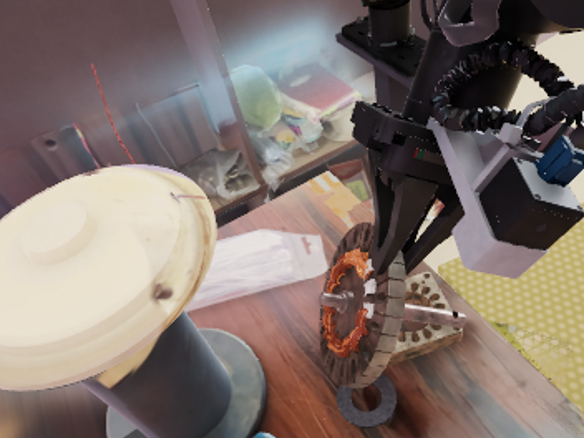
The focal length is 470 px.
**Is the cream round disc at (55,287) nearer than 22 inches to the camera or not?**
yes

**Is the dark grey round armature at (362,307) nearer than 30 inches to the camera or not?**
yes

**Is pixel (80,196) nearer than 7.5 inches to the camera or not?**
no

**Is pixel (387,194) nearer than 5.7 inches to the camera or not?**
no

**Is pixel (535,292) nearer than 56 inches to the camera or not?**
yes

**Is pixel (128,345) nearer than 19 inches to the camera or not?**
yes

